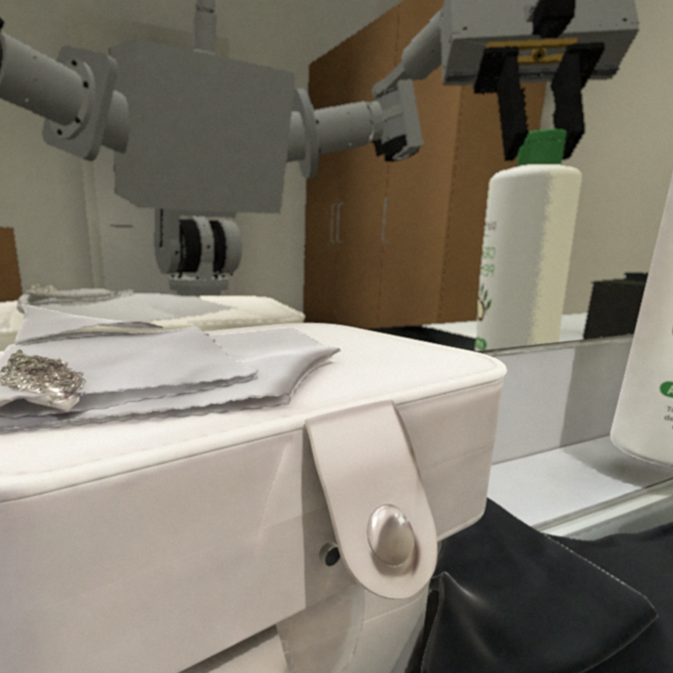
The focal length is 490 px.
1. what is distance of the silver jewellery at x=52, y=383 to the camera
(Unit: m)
0.099
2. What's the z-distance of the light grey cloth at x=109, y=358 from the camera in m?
0.129
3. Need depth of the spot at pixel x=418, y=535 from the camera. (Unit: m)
0.115
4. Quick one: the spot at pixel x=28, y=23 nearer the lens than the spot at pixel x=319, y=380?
No
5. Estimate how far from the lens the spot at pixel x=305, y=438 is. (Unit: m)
0.114
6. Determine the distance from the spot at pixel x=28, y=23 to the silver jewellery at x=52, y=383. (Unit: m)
0.158
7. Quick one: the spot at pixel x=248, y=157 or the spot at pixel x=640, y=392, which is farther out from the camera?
spot at pixel x=640, y=392
